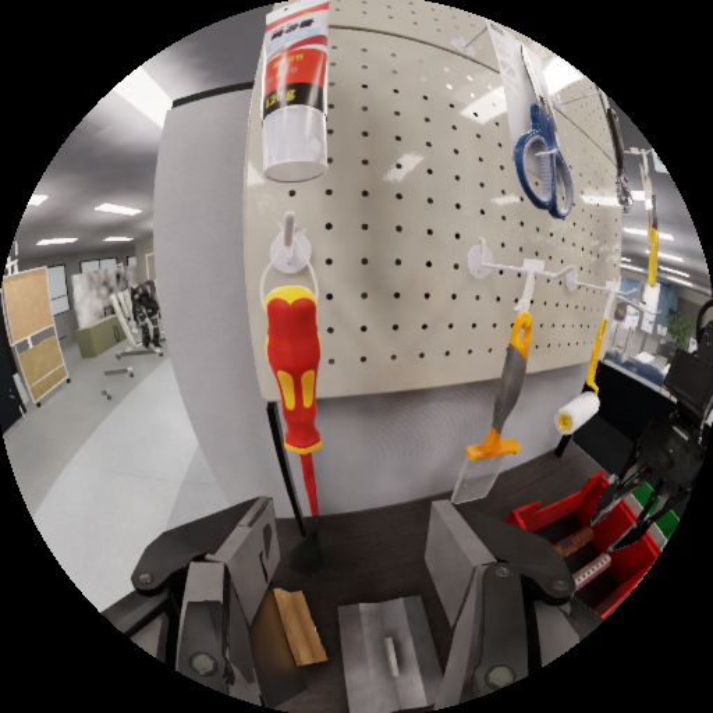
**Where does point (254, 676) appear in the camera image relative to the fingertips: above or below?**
below

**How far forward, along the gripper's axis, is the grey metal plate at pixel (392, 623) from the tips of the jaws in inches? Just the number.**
5

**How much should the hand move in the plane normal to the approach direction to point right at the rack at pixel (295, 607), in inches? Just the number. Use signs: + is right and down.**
-3, 10

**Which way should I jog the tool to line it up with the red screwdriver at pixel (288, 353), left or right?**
left

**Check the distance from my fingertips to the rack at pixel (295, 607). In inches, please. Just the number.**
12

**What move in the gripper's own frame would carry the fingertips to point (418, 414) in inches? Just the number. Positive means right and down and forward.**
3, 0, 9

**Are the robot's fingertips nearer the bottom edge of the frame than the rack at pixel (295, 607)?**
no

